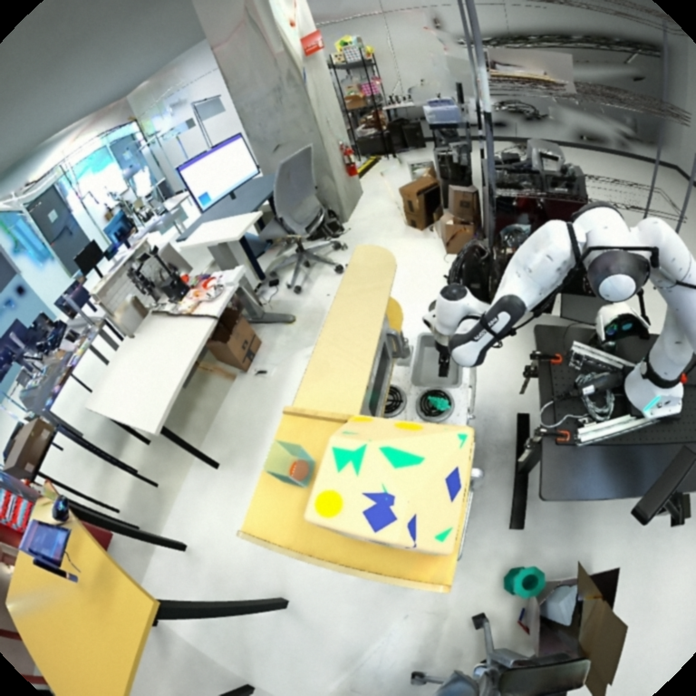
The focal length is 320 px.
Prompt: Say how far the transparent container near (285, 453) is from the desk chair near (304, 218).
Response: 224.1 cm

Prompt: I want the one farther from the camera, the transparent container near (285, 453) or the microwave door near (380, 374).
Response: the microwave door

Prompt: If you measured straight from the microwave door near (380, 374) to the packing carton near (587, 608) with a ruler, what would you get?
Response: 95.5 cm

